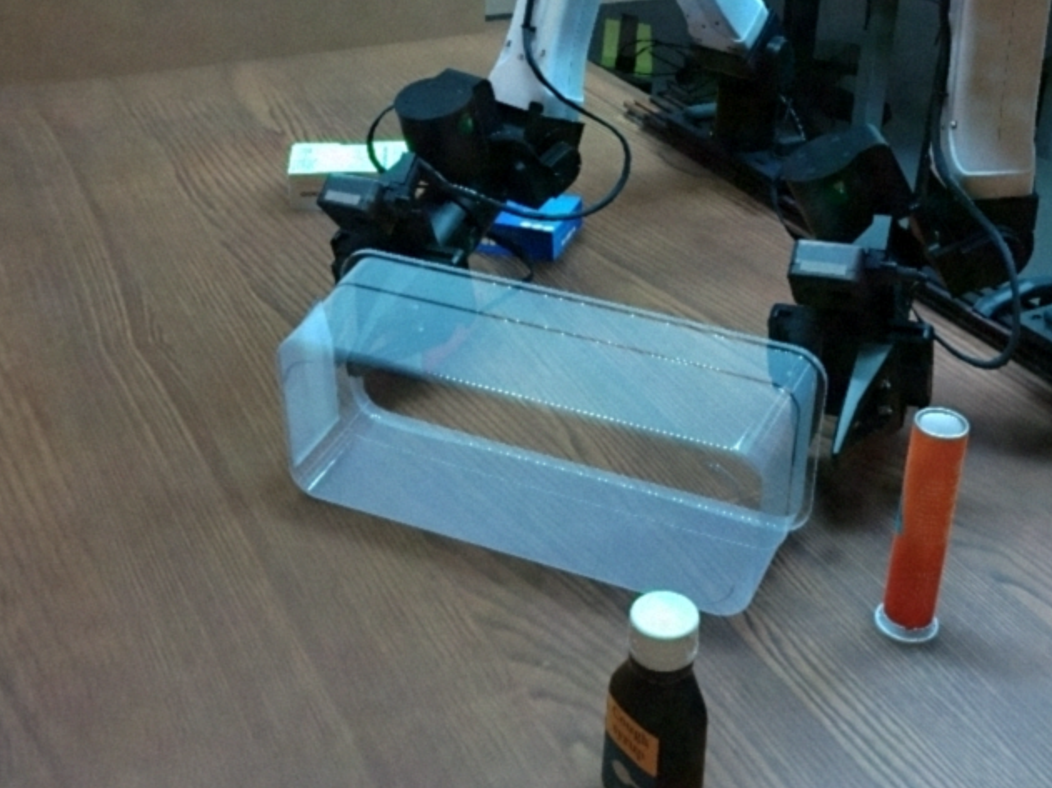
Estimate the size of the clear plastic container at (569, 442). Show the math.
True size ~ 32.3 cm
Edges: (275, 365), (813, 493)
Size in pixels = sqrt((813 - 275)**2 + (493 - 365)**2) = 553 px
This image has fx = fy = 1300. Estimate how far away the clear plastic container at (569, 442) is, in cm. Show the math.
Depth = focal length * true size / size in pixels = 1300 * 32.3 / 553 = 75.9 cm
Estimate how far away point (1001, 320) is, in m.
1.027
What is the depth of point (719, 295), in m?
1.081
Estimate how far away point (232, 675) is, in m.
0.664
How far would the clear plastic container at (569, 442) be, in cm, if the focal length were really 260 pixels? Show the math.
Depth = focal length * true size / size in pixels = 260 * 32.3 / 553 = 15.2 cm
